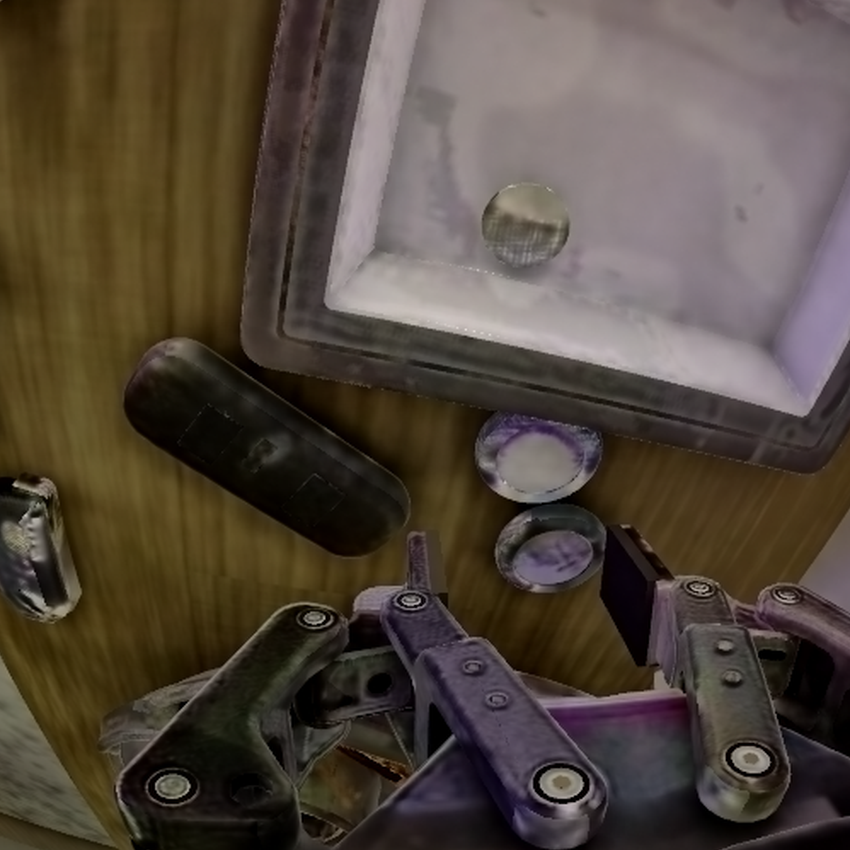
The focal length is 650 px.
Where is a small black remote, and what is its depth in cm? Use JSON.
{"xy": [210, 438], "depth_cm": 17.6}
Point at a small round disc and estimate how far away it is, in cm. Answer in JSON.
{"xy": [535, 564], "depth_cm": 20.6}
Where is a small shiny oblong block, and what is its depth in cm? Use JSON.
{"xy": [29, 540], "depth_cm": 20.4}
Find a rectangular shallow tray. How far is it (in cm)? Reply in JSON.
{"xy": [723, 118], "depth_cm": 12.7}
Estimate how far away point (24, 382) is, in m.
0.184
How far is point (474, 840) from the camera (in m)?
0.067
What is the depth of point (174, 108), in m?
0.136
